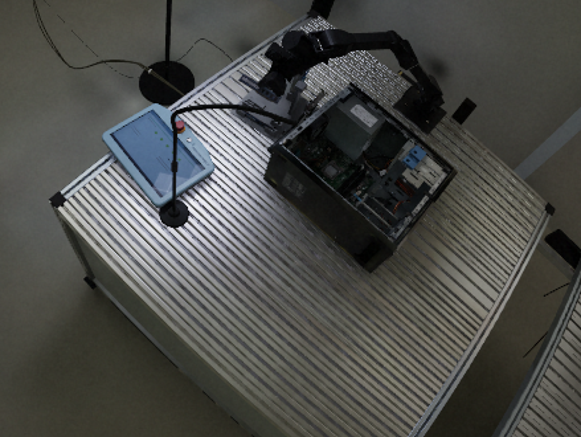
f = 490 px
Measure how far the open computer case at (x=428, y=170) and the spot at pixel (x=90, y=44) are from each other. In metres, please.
Around 2.06 metres.
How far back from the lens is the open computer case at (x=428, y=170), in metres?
Around 1.38 metres.
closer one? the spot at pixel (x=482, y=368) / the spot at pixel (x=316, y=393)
The spot at pixel (x=316, y=393).
